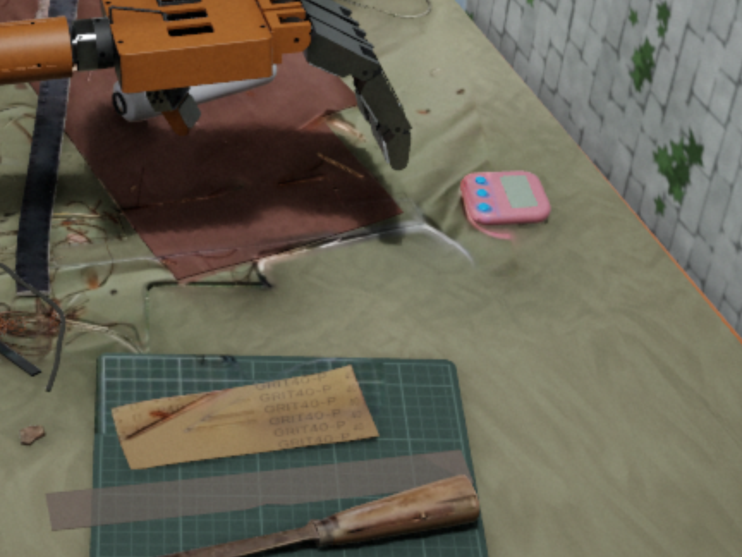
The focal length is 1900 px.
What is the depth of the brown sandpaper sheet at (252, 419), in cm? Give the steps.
Actual size ≈ 20.2 cm
Opposite edges: (120, 443), (365, 400)
Size in the image = √((365 - 120)² + (443 - 400)²) = 249 px
Depth = focal length × actual size / size in the image = 1900 × 20.2 / 249 = 154.1 cm
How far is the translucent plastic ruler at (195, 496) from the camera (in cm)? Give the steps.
Actual size ≈ 33.0 cm
Opposite edges: (48, 512), (468, 468)
Size in the image = √((468 - 48)² + (512 - 468)²) = 422 px
Depth = focal length × actual size / size in the image = 1900 × 33.0 / 422 = 148.6 cm
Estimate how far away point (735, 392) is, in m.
1.617
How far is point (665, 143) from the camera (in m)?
1.758
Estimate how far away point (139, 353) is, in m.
1.576
